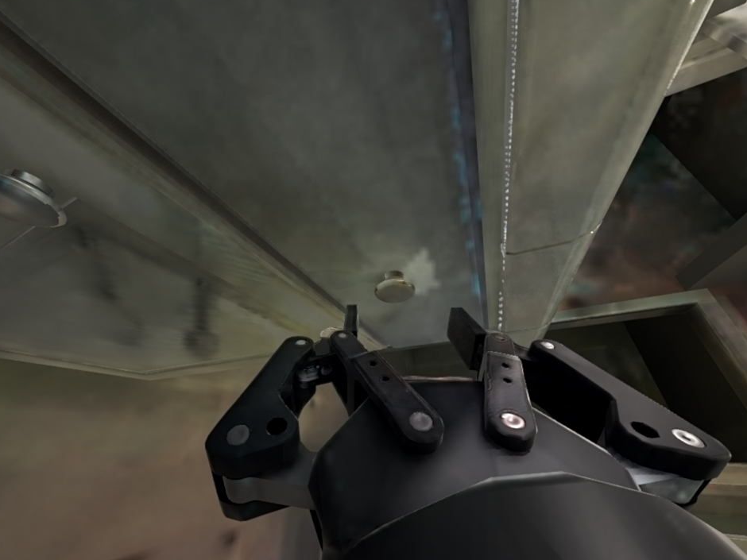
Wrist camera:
In my own camera frame, to point at the surface at (397,271) I have to go up.
The side-to-side move that centers the gripper on the surface at (25,291) is 328 mm left.
Laterally, the surface at (369,295) lies away from the gripper tips by 19 mm left.
Measured along the approach axis, the fingertips are short of the surface at (25,291) by 64 mm.
The depth of the surface at (369,295) is 240 mm.
